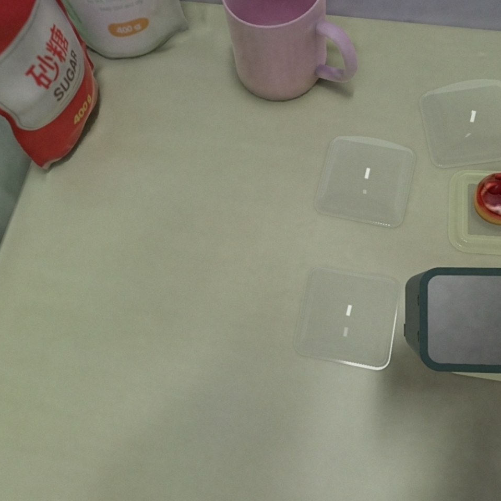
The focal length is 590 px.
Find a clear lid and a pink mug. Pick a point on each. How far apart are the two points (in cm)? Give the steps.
Clear lid: at (341, 330), depth ≈ 42.2 cm
Pink mug: at (295, 35), depth ≈ 45.2 cm
Gap across the image ≈ 22.2 cm
Depth gap = 45.2 − 42.2 = 3.0 cm
Total distance = √(gap across the image² + depth gap²) = √(22.2² + 3.0²) = 22.4 cm
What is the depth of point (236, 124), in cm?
52.3
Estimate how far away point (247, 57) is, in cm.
48.2
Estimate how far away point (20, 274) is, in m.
0.50
